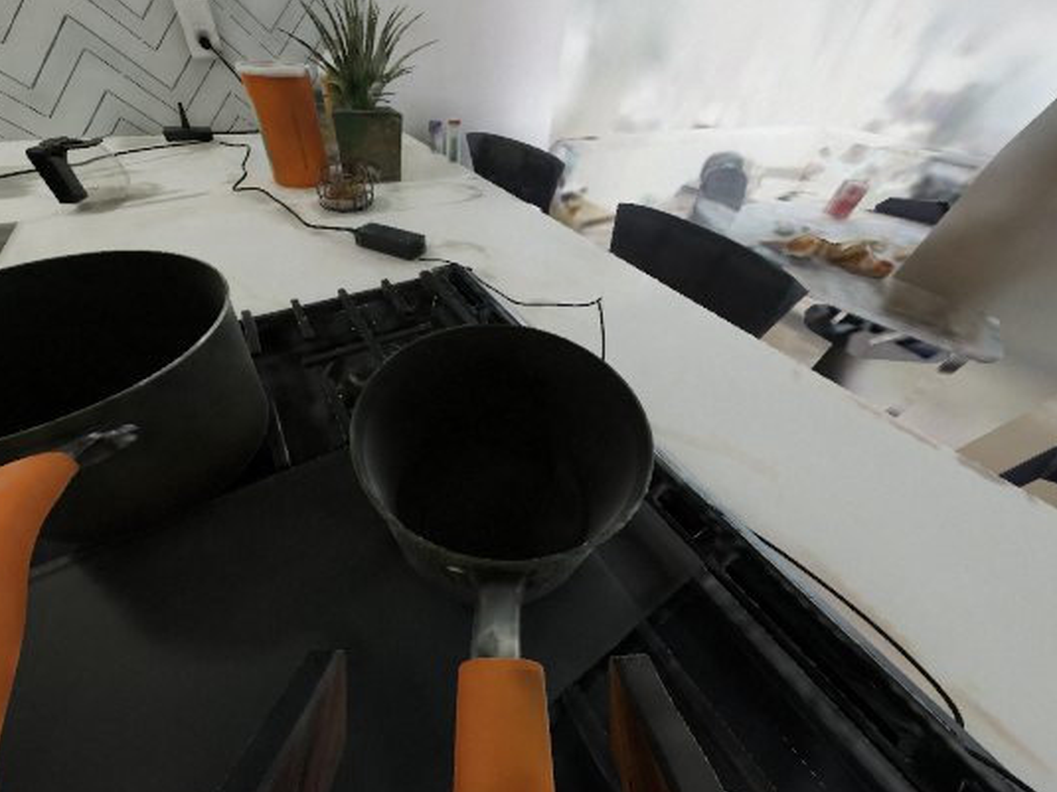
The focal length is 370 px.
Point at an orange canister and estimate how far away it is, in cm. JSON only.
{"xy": [279, 115], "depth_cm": 76.3}
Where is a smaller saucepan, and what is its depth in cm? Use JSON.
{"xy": [469, 439], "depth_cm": 32.8}
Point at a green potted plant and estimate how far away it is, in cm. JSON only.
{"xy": [376, 137], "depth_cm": 86.4}
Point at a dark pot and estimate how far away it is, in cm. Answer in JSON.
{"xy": [93, 392], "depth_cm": 31.8}
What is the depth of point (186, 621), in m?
0.229
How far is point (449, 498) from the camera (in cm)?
29.2
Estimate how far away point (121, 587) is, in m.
0.240
